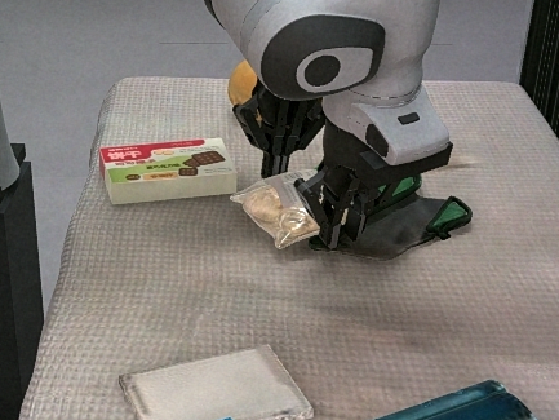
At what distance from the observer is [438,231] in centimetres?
117.6

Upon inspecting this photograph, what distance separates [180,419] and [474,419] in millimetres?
240

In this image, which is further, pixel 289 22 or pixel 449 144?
pixel 449 144

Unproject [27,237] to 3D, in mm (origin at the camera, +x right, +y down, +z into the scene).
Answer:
(-318, 34, 1324)

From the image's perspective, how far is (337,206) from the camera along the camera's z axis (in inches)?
42.92

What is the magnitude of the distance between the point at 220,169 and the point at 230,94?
219 millimetres

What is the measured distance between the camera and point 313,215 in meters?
1.080

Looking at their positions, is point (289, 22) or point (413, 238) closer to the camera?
point (289, 22)

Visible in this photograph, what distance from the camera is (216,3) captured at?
96.9 centimetres

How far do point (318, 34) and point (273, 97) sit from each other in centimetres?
32.7

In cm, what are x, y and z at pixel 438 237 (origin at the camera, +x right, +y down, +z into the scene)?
(17.4, 3.0, 118.3)

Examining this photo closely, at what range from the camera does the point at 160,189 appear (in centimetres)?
123.1

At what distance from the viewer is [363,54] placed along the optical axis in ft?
2.985

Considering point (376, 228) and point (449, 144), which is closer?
point (449, 144)

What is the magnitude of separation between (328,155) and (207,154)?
27.6 cm

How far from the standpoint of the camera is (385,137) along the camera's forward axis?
0.965 metres

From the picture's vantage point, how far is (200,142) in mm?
1317
